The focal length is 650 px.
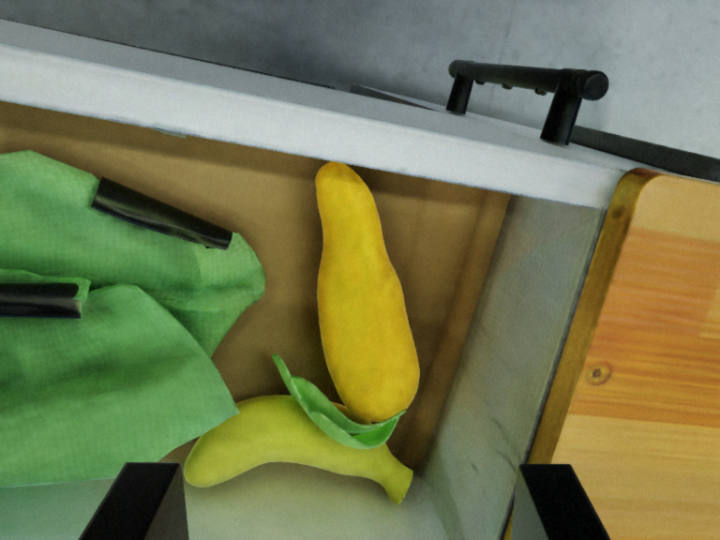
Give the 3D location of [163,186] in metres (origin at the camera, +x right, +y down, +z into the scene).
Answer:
(-0.071, -0.030, 0.233)

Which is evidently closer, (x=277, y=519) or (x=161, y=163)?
(x=161, y=163)

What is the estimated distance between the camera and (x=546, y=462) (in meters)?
0.208

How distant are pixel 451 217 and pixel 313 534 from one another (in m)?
0.135

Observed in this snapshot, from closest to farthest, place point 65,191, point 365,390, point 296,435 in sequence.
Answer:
1. point 65,191
2. point 365,390
3. point 296,435

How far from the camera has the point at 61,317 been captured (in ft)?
0.723

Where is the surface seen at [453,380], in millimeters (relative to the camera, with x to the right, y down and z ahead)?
(41, 48, 282)

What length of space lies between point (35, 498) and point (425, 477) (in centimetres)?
16.2

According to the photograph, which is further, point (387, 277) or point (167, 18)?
point (167, 18)

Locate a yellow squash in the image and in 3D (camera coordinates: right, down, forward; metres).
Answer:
(357,281), at (-0.001, 0.004, 0.227)

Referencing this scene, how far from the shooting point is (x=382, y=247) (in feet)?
0.752

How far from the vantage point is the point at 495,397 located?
0.242m

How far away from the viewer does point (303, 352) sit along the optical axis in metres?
0.273

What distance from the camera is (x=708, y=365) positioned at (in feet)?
0.671

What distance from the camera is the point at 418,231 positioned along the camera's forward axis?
0.258 metres

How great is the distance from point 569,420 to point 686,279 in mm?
55

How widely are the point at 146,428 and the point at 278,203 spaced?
9.2 cm

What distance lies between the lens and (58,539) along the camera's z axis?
0.736 ft
